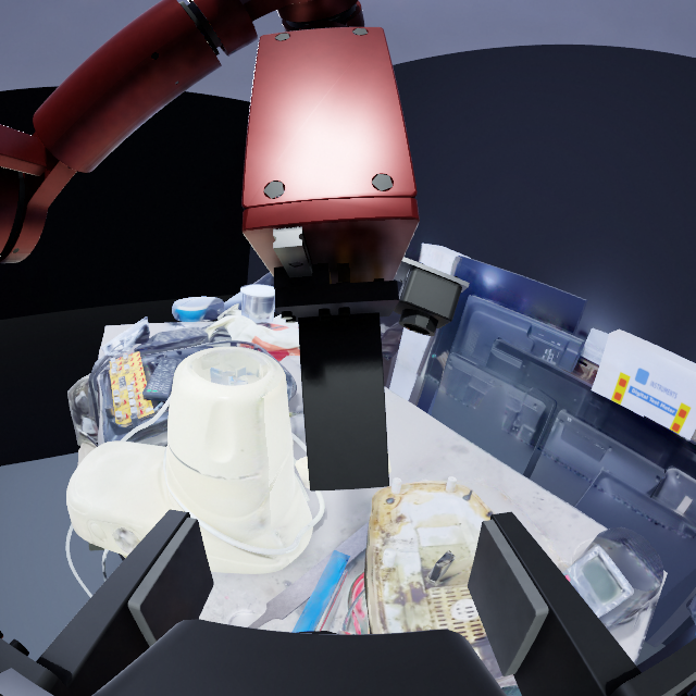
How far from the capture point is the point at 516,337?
162.0 cm

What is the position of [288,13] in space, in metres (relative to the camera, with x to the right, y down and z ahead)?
(-0.038, -0.212, 0.148)

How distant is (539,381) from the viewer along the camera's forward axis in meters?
1.401

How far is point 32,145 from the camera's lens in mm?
130

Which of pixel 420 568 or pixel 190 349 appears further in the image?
pixel 190 349

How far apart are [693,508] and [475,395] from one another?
1150mm

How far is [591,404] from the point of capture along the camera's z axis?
1.211 m

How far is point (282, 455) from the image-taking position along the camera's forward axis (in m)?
0.369

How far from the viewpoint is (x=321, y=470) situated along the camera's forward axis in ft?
0.387

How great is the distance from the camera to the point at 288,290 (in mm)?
103

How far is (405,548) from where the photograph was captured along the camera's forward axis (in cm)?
41.7

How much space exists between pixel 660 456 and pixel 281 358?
149.4cm

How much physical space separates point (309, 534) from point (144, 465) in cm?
26.0

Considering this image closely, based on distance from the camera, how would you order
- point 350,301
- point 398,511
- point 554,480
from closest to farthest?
point 350,301 < point 398,511 < point 554,480

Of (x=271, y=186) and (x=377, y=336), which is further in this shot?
(x=377, y=336)

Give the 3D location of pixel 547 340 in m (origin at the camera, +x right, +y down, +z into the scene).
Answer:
(0.957, -0.034, 1.496)

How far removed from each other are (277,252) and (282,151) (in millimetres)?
28
